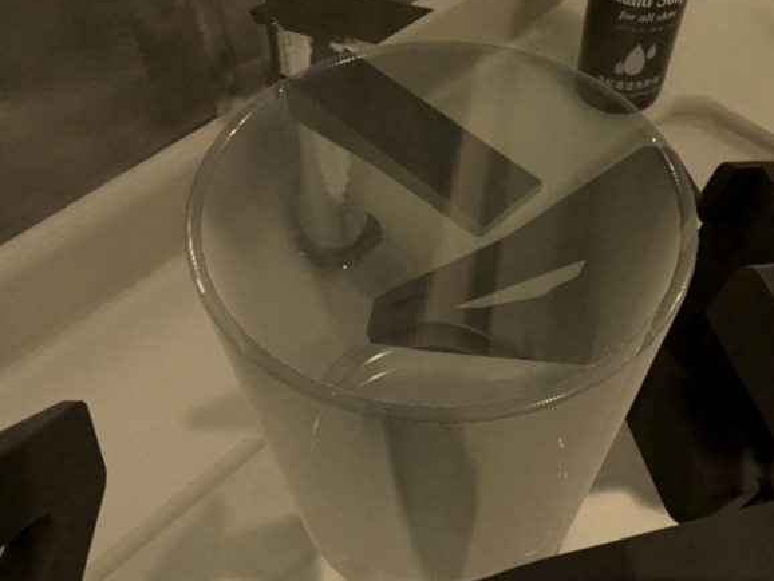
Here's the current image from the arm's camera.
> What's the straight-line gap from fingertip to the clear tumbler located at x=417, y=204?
5.8 centimetres.
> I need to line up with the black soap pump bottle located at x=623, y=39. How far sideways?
Right 11.7 centimetres.
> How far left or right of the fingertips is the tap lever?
Left 4.2 centimetres.
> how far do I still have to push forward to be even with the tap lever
27.2 centimetres.
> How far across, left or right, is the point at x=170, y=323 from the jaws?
Left 14.3 centimetres.
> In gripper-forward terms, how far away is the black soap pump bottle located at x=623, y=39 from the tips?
41.9 centimetres.
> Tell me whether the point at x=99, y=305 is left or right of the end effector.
Left.
